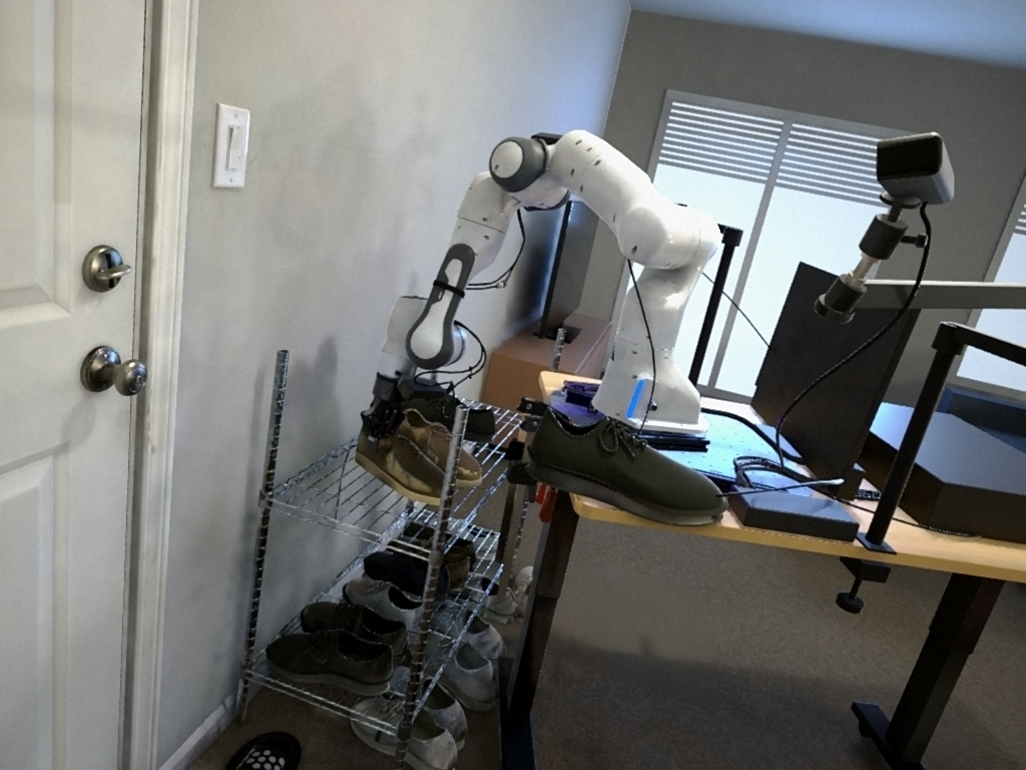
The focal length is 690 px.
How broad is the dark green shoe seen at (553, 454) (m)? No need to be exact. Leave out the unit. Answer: 0.1
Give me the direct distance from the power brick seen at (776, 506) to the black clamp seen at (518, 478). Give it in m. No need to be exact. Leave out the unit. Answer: 0.4
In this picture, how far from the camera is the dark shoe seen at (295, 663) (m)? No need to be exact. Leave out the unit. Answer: 1.5
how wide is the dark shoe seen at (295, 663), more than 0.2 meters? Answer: no
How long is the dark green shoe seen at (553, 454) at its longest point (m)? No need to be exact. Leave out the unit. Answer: 0.3
